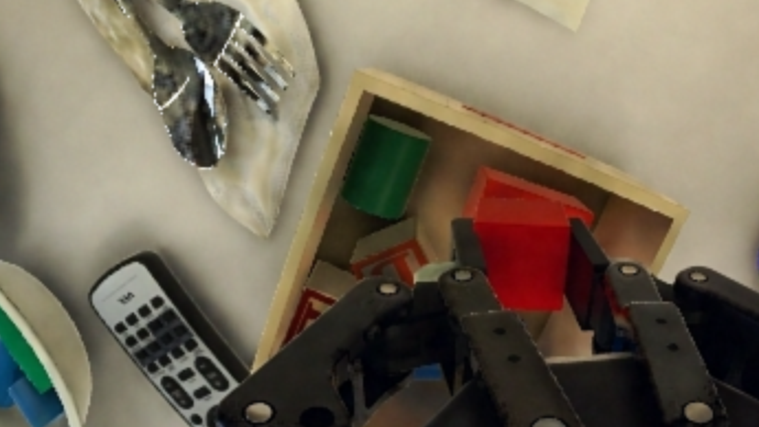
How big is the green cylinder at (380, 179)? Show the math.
Actual size: about 3.9 cm
Endpoints: (368, 213), (401, 123)
Apparent size = sqrt((401 - 368)^2 + (213 - 123)^2) = 96 px
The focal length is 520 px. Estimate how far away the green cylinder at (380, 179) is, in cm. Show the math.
Depth = focal length * actual size / apparent size = 520 * 3.9 / 96 = 21.1 cm
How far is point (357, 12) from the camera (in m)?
0.218
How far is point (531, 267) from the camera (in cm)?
15.5
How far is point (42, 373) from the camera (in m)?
0.209
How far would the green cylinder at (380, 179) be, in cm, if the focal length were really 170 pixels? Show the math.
Depth = focal length * actual size / apparent size = 170 * 3.9 / 96 = 6.9 cm
